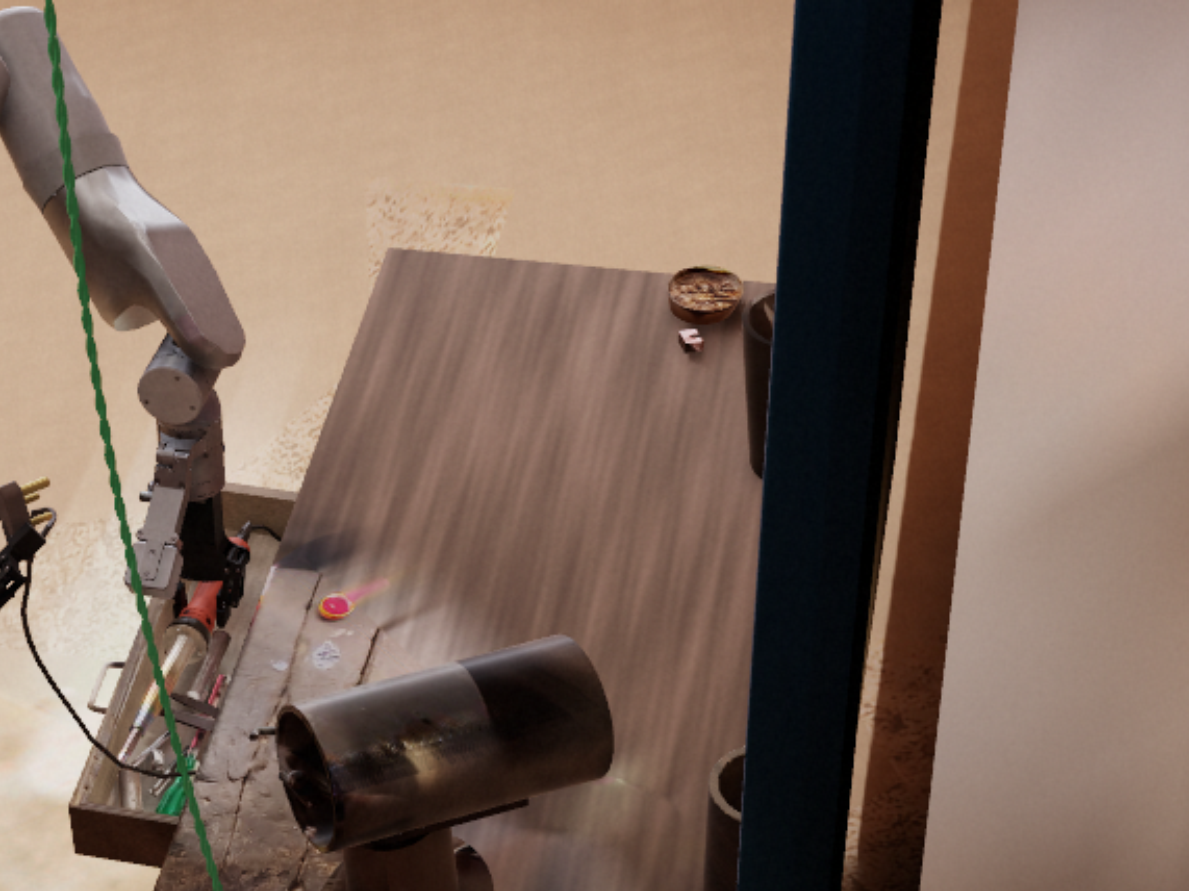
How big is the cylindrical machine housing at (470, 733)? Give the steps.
Physical size: about 25.0 cm
Edges: (283, 785), (605, 697)
Size in the image = sqrt((605 - 283)^2 + (785 - 697)^2) = 334 px
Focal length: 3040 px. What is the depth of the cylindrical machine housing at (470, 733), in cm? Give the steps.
Distance from the camera = focal length * physical size / size in the image = 3040 * 25.0 / 334 = 227.5 cm
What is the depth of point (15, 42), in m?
2.629
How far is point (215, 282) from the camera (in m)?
2.588
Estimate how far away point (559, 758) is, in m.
2.253
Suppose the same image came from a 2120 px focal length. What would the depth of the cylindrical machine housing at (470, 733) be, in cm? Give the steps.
Distance from the camera = focal length * physical size / size in the image = 2120 * 25.0 / 334 = 158.7 cm
